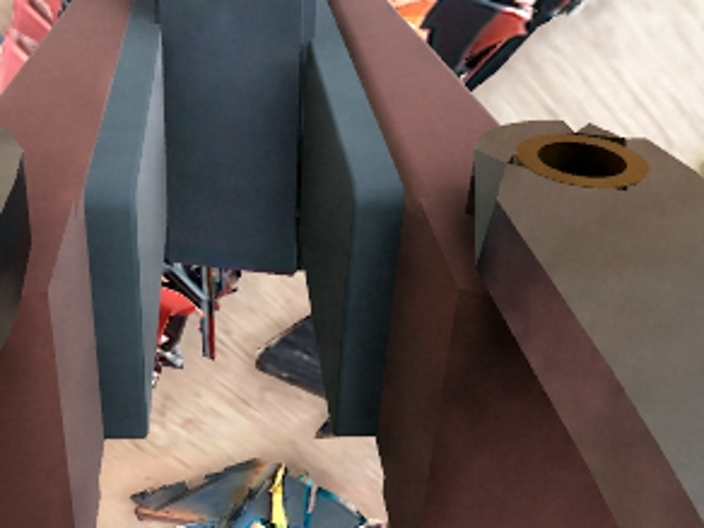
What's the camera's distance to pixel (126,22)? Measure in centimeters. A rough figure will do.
about 8 centimeters
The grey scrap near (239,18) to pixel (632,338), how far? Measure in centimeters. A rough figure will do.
about 5 centimeters
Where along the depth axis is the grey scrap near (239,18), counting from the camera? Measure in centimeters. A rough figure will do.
about 8 centimeters
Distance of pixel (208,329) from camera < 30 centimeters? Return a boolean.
true
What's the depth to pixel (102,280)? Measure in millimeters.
about 53 millimeters
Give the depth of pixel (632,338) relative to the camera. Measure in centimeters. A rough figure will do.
about 3 centimeters
